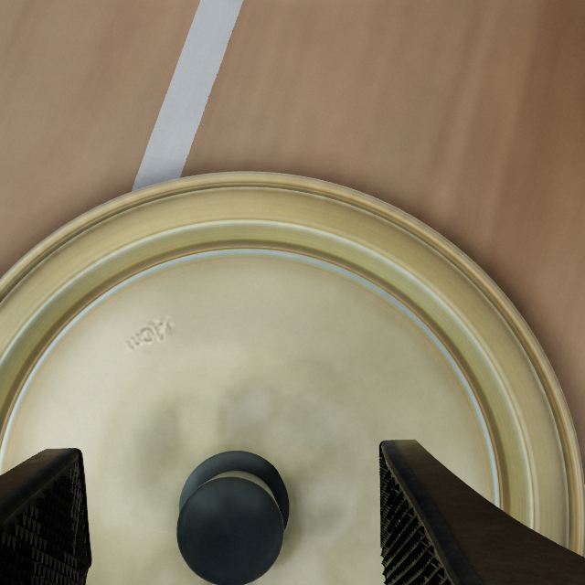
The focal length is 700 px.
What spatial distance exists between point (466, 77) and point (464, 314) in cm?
6.6

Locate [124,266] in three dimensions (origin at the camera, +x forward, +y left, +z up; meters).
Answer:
(0.186, 0.044, 0.007)

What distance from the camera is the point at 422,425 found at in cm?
17.7

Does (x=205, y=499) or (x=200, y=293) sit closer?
(x=205, y=499)

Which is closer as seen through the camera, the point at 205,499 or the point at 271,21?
the point at 205,499

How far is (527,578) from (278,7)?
0.168m

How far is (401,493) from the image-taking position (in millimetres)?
97

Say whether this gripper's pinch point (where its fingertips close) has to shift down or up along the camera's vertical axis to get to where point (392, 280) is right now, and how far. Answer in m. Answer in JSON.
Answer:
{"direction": "up", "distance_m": 0.037}

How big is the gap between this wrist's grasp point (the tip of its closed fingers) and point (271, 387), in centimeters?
5.7

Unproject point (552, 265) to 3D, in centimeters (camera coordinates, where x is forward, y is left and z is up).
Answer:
(18.7, -6.9, 0.7)

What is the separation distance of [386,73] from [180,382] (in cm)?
10.0

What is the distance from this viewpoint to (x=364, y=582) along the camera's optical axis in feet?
0.561

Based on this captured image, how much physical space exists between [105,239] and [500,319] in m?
0.103

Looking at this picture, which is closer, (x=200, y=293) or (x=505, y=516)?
(x=505, y=516)

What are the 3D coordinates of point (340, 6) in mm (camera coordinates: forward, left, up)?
(194, -13, 79)

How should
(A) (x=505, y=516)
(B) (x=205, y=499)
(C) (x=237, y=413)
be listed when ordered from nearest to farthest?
1. (A) (x=505, y=516)
2. (B) (x=205, y=499)
3. (C) (x=237, y=413)

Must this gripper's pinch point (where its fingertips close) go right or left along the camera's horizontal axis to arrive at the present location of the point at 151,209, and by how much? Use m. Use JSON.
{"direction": "left", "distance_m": 0.028}

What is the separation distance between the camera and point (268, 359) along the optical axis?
17.6 centimetres

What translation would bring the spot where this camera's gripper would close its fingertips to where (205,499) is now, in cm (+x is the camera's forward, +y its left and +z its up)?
(3.0, 1.0, -1.0)

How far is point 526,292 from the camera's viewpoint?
0.186 m

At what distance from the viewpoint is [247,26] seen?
19.4 centimetres

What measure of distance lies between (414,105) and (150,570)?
139 mm

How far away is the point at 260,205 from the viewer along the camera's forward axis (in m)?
0.181

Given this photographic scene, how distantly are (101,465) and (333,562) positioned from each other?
0.203 ft

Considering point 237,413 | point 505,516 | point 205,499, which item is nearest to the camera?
point 505,516

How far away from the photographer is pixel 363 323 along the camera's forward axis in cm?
18.1

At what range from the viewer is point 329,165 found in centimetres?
19.1
